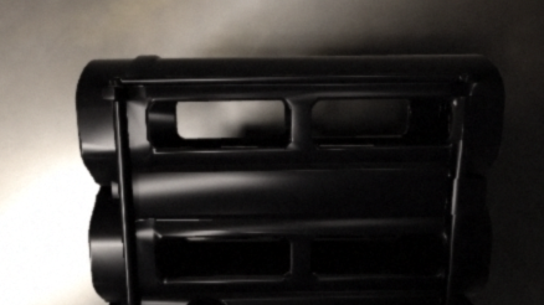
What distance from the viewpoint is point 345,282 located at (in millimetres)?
64

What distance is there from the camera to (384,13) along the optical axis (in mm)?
95

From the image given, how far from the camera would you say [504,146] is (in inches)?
3.89

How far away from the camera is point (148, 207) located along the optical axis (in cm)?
6.2

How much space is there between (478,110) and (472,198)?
1.3 centimetres

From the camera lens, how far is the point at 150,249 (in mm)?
62

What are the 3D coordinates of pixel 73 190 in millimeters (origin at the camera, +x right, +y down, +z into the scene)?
(-50, 10, 98)

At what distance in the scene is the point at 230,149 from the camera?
6.1 centimetres

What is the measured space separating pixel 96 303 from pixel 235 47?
7.5cm

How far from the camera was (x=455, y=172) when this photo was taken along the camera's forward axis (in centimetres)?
6.0

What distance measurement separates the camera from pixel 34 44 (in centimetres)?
9.4

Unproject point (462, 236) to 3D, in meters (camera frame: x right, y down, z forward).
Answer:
(0.030, 0.014, 0.063)

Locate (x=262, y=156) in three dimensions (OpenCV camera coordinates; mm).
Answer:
(-1, 1, 61)

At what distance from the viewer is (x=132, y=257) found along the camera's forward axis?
61 mm
